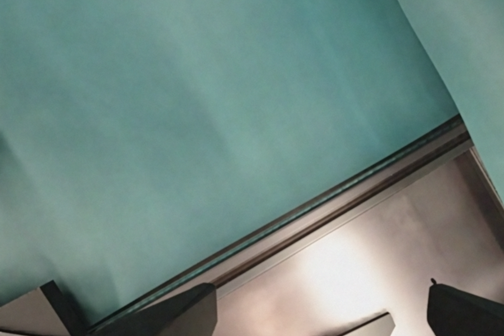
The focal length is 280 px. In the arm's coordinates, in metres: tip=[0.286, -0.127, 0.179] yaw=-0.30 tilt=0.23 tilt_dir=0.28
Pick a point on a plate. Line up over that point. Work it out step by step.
Plate: at (379, 331)
Where the gripper would land: (268, 240)
Offset right in the image ≈ 0.084 m
Offset up in the image ≈ -0.073 m
Image right, in the arm's axes = (cos(yaw), sin(yaw)) = (cos(-0.30), sin(-0.30)) = (0.955, -0.296)
Image up, in the arm's axes = (-sin(yaw), cos(yaw)) = (0.296, 0.955)
Move = offset right · image right + offset up · image up = 0.084 · (0.955, -0.296) + (-0.073) · (0.296, 0.955) = (0.059, -0.095) m
New position = tip + move = (0.286, -0.127) + (0.059, -0.095) = (0.345, -0.222) m
Distance to move = √(0.059² + (-0.095)²) = 0.112 m
Lined up before moving (within 0.02 m)? 0.112 ≥ 0.02, so no
